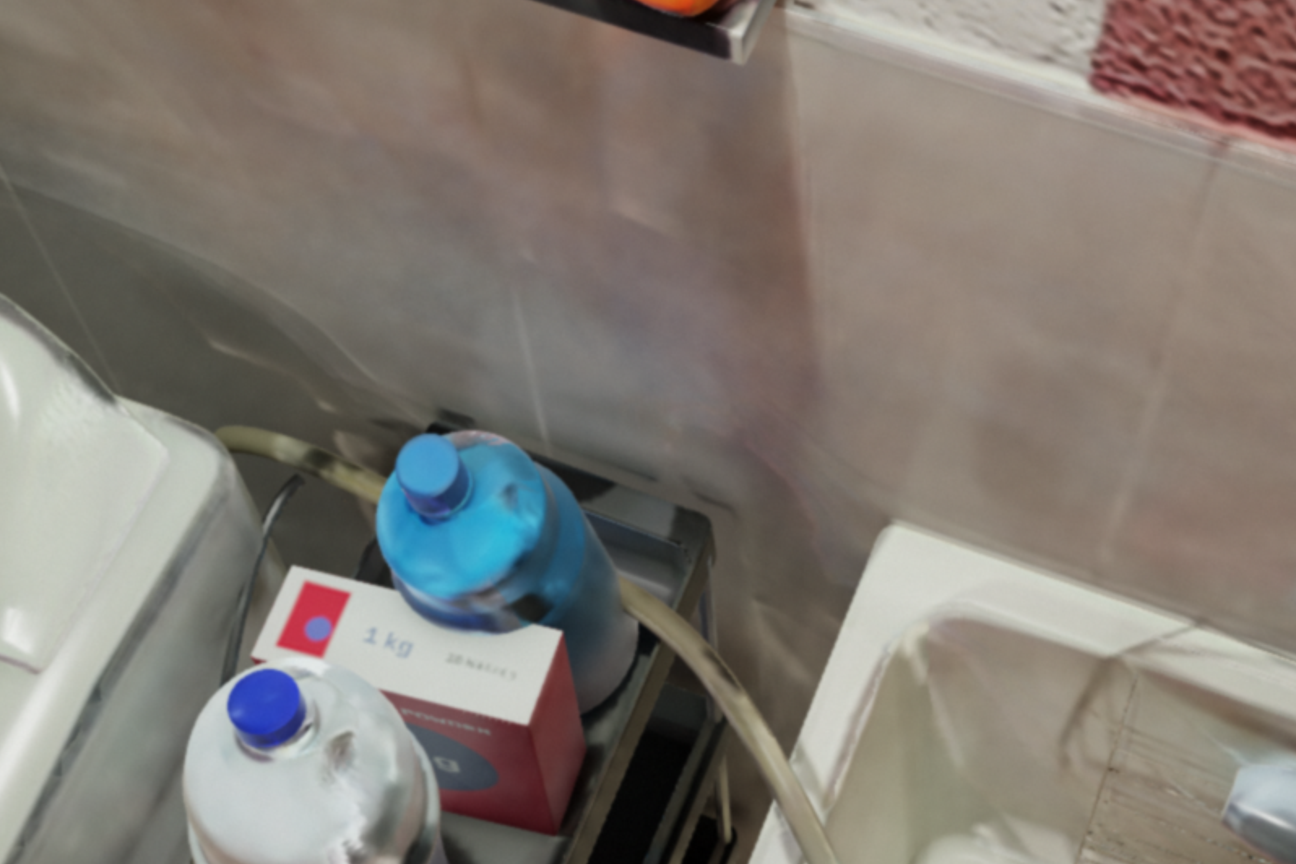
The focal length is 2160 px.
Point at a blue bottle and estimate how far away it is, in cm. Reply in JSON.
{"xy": [510, 583], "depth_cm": 98.1}
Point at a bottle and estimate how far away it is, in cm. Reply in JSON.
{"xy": [351, 804], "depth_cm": 88.1}
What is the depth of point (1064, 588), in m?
1.111
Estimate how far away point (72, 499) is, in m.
1.049
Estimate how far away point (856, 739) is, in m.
1.084
